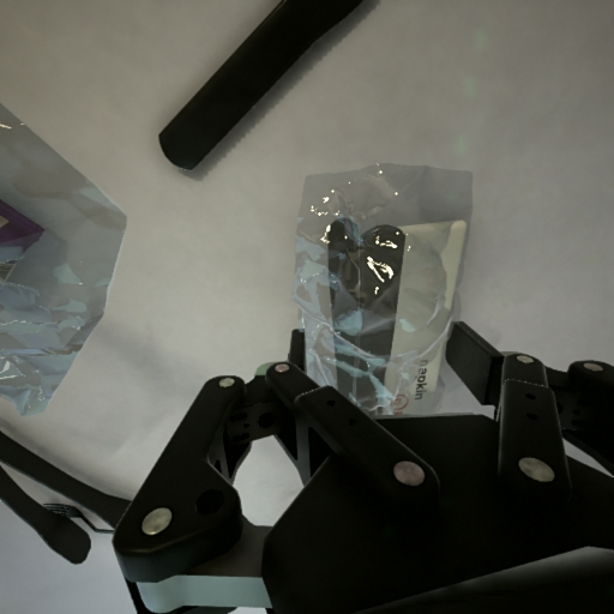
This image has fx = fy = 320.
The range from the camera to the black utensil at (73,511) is 28.5 centimetres.
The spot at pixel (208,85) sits 11.1 centimetres from the camera.
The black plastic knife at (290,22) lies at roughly 10.2 centimetres from the camera.
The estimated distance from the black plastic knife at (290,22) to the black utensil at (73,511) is 38.2 centimetres.
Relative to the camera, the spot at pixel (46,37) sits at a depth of 10.6 centimetres.
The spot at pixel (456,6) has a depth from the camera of 10.4 centimetres.
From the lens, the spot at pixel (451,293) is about 13.6 centimetres away.
